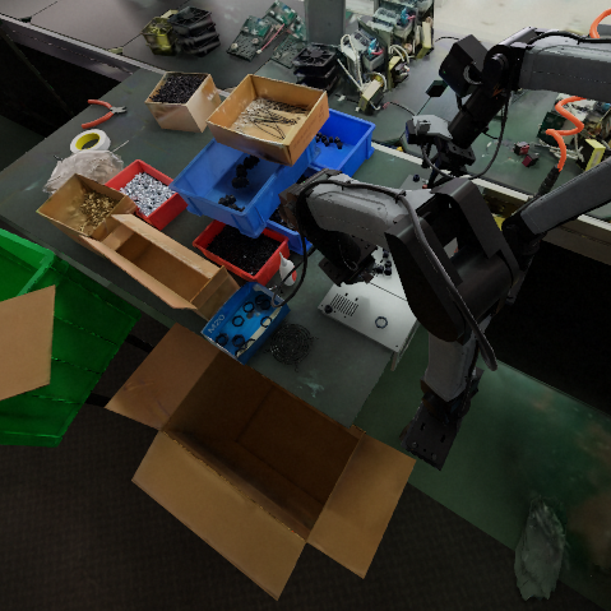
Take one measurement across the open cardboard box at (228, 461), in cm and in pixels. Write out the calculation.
Actual span ≈ 76.3 cm
Opposite edges: (113, 396), (377, 547)
Apparent span = √((377 - 113)² + (547 - 396)²) = 304 px
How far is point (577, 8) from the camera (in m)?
1.21
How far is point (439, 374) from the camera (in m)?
0.46
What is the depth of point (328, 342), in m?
0.71
